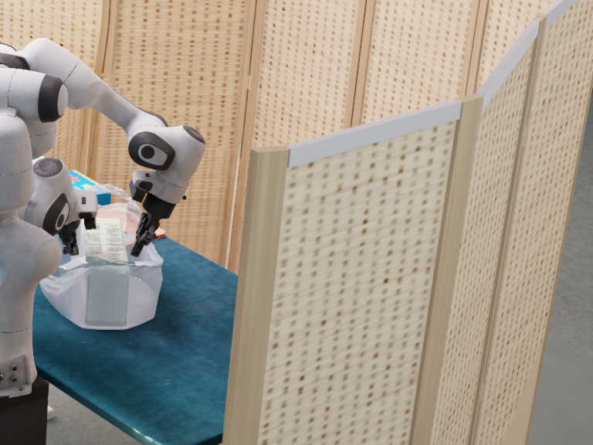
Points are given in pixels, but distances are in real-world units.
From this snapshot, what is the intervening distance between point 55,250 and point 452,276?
1002 millimetres

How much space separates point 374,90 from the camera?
195.51 inches

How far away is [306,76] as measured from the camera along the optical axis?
519.8 centimetres

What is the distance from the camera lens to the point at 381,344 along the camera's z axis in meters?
3.12

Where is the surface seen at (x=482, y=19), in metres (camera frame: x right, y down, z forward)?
(0.470, -0.511, 4.486)

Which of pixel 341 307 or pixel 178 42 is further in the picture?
pixel 178 42

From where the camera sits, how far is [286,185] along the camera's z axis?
2.78 m

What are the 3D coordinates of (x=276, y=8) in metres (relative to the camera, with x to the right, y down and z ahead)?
(-0.060, -0.633, 5.259)

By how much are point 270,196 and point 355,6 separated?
2269 millimetres

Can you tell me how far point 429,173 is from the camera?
9.951 feet

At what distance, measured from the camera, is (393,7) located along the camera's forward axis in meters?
4.83

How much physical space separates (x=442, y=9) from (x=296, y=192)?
1947 mm

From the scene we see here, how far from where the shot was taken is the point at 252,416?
2.94 metres

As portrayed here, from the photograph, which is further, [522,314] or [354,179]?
[522,314]

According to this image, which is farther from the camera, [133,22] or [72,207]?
[133,22]

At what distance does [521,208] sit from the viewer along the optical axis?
12.342ft

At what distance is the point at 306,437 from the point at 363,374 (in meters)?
0.15

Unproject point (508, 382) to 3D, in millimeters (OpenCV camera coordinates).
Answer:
(488, 369, 4098)

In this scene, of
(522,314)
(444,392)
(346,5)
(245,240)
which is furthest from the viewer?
(346,5)

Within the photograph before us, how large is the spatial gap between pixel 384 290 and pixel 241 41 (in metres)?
2.41

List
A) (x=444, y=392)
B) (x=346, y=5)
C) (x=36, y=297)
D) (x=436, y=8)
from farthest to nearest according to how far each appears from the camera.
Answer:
(x=346, y=5), (x=436, y=8), (x=36, y=297), (x=444, y=392)

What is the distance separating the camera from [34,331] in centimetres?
423.3

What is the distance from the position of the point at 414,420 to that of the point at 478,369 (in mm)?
525
